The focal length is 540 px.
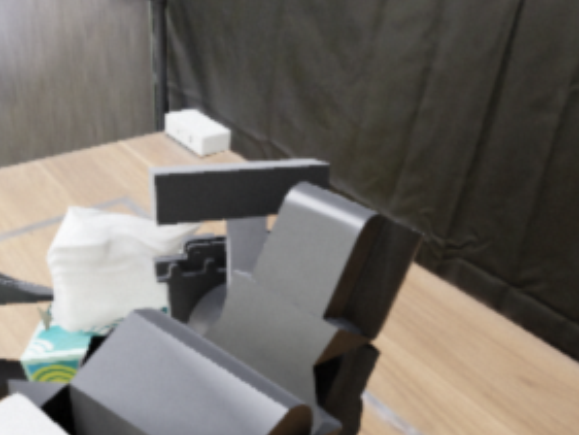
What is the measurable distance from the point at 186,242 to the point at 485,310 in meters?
0.589

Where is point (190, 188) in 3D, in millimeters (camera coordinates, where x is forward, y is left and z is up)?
(262, 47, 14)

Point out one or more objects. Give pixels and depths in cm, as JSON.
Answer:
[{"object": "white power socket box", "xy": [219, 141], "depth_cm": 111.9}]

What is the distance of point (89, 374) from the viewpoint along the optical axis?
0.544 feet

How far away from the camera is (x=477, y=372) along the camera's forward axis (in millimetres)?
678

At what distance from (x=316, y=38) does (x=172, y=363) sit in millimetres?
772

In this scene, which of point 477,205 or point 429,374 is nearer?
point 429,374

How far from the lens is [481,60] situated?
26.18 inches

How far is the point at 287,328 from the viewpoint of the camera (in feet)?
0.670

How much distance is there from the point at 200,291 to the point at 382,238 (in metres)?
0.131

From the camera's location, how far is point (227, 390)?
0.546 feet

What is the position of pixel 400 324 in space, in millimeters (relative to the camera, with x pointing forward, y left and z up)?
(740, -154, -146)

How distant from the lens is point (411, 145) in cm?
80.3

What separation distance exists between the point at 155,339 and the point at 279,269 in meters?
0.054

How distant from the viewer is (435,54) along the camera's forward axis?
0.726m

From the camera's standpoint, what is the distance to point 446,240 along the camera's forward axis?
0.806 meters
